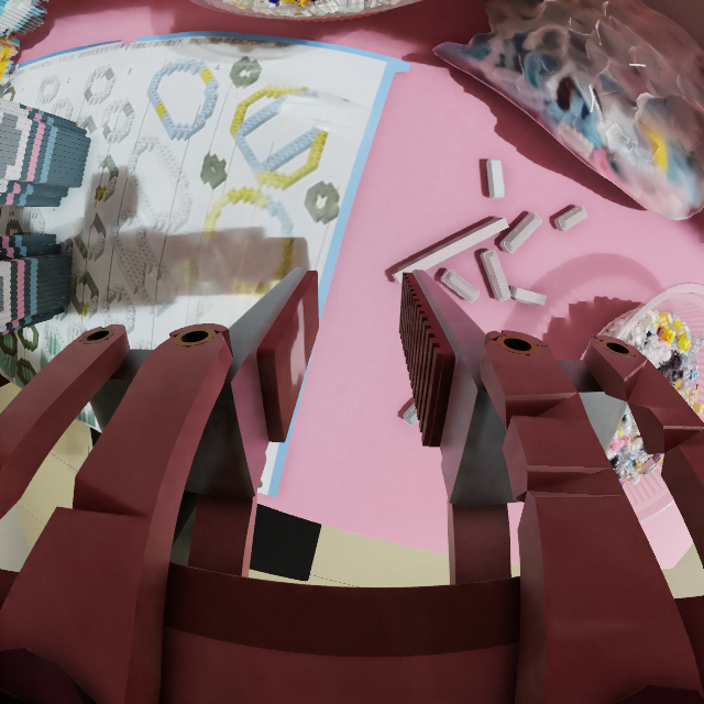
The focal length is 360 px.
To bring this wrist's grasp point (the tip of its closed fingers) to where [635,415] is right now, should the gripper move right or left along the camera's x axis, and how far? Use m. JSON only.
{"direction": "right", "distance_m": 0.031}

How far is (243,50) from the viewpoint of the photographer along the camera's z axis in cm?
13.8

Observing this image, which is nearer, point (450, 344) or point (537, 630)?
point (537, 630)

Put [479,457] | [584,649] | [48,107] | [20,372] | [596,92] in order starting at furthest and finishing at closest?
[20,372] > [48,107] > [596,92] > [479,457] > [584,649]

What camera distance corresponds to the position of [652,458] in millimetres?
172

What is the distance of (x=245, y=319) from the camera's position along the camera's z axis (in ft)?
0.21

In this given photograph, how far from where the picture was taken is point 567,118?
116 millimetres

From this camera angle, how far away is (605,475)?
0.02 metres

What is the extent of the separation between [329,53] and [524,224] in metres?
0.14

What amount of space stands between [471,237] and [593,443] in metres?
0.15

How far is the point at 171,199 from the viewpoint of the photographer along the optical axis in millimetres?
163

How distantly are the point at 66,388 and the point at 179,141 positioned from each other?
0.586ft

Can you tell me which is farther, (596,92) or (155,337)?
(155,337)

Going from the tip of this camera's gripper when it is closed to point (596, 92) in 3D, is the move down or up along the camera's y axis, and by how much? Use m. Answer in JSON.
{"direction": "up", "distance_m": 0.093}

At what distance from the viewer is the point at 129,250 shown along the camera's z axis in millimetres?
171

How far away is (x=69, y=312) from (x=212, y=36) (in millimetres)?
192

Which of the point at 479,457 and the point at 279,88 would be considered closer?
the point at 479,457

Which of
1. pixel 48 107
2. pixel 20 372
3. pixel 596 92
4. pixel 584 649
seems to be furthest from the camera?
pixel 20 372

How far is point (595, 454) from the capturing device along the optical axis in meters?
0.02

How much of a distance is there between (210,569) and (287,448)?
0.530 ft

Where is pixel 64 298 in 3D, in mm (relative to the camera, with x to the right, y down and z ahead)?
(-181, -34, 171)

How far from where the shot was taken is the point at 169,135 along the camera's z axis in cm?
15.2

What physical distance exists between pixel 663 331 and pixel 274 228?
0.748 ft

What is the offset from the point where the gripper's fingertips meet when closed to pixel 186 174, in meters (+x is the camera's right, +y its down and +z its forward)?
(-0.090, -0.079, 0.050)

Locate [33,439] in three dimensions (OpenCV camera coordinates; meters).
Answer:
(-0.033, 0.009, 0.025)

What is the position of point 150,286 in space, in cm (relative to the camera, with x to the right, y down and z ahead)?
(-11.3, -3.7, 17.5)

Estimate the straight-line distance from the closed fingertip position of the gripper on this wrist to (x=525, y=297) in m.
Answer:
0.11
